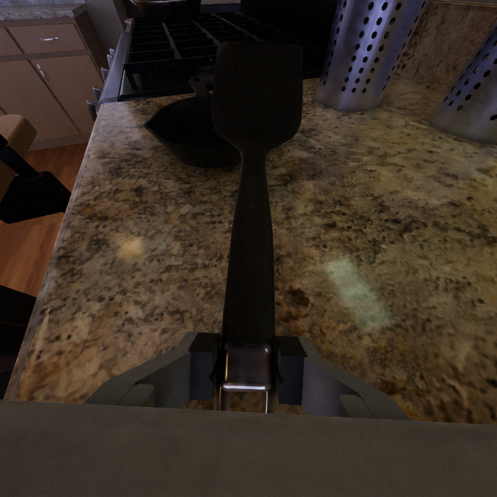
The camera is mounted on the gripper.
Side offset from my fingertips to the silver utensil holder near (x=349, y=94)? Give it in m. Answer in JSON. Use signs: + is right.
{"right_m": 0.162}
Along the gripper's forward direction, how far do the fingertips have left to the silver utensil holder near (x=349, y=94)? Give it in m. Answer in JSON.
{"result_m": 0.229}
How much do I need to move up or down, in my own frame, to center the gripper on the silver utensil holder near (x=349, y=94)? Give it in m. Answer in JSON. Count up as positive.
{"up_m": 0.289}
